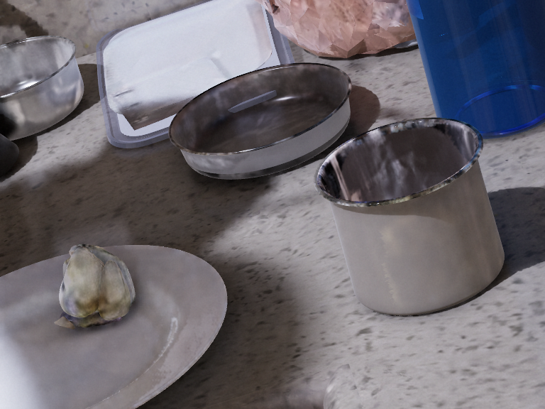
Let me know the depth of the garlic at (x=87, y=296).
A) 0.33m B) 1.27m C) 2.50m D) 0.65m
B
Does the steel bowl at (x=245, y=145) lie beyond 2.9m of the camera?
A) No B) Yes
A
How far from the camera would you say the metal cup at (x=426, y=199) is?
A) 2.49m B) 1.16m
B
Depth to the point at (x=223, y=260), please.
A) 1.32m B) 3.43m C) 2.13m
A
